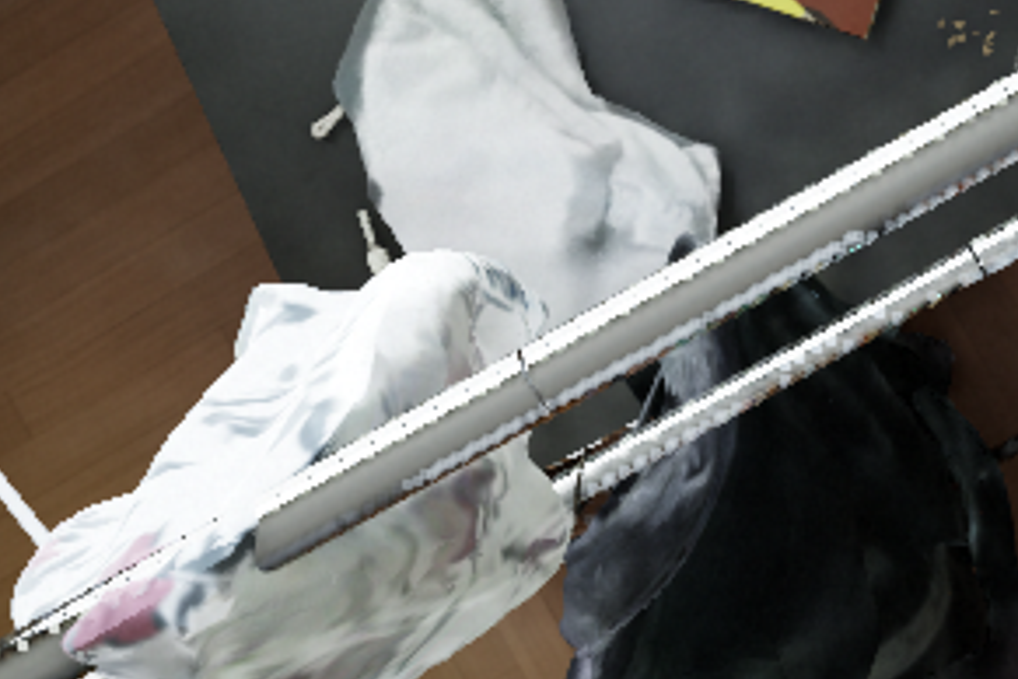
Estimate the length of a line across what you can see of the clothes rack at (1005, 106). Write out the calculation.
Real size ≈ 2.3 cm
Opposite edges: (681, 259), (717, 325)
Apparent size = √((717 - 681)² + (325 - 259)²) = 75 px
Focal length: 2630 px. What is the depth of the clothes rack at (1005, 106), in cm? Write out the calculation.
Distance from the camera = focal length · real size / apparent size = 2630 · 2.3 / 75 = 80.7 cm
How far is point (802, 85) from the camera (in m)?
1.993
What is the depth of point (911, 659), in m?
2.210
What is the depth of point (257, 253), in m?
2.517
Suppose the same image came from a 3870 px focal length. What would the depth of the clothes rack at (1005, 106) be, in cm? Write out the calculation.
Distance from the camera = focal length · real size / apparent size = 3870 · 2.3 / 75 = 118.7 cm
